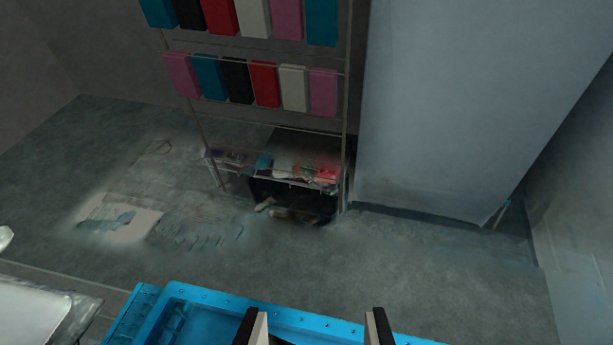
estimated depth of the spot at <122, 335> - 185 millimeters.
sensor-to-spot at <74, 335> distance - 186 millimeters.
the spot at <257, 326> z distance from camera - 113 millimeters.
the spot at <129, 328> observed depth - 189 millimeters.
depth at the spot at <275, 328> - 182 millimeters.
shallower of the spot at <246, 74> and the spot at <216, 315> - The spot at <216, 315>.
